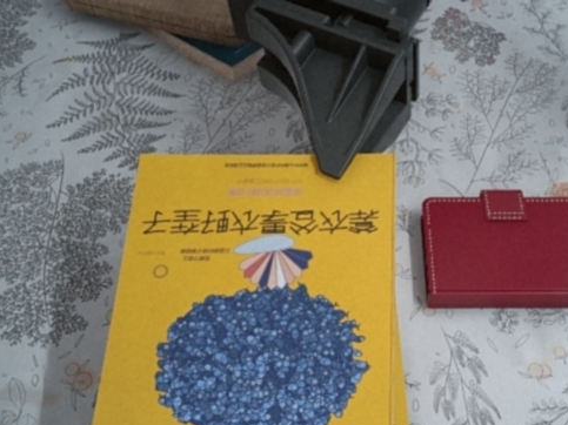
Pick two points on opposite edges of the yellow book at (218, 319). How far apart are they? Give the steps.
Actual size ≈ 14.3 cm
Endpoints: (111, 318), (395, 322)
Size in pixels = √((395 - 111)² + (322 - 318)²) = 284 px
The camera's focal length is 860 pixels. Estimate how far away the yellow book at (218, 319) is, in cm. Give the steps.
Depth = focal length · actual size / size in pixels = 860 · 14.3 / 284 = 43.3 cm
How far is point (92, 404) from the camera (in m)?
0.487
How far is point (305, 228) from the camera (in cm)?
45.6
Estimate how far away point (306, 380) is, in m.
0.414
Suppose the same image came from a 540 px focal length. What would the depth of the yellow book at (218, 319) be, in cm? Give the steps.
Depth = focal length · actual size / size in pixels = 540 · 14.3 / 284 = 27.2 cm
